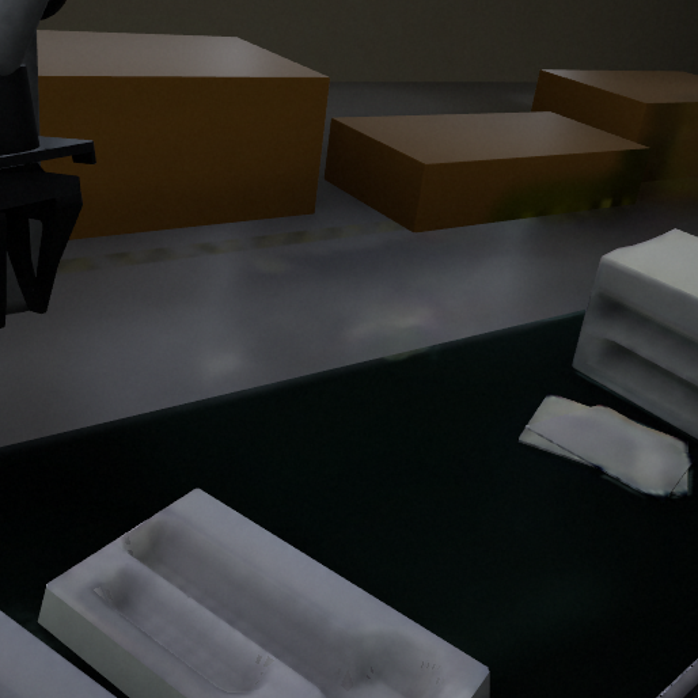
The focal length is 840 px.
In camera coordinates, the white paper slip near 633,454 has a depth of 561 mm.
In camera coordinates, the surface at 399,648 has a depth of 380 mm.
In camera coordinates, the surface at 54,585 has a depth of 380 mm.
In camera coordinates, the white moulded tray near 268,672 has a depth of 356 mm.
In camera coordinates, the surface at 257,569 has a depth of 403 mm.
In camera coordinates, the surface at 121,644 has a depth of 359 mm.
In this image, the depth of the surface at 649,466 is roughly 550 mm.
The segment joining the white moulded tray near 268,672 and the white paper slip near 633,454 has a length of 310 mm.
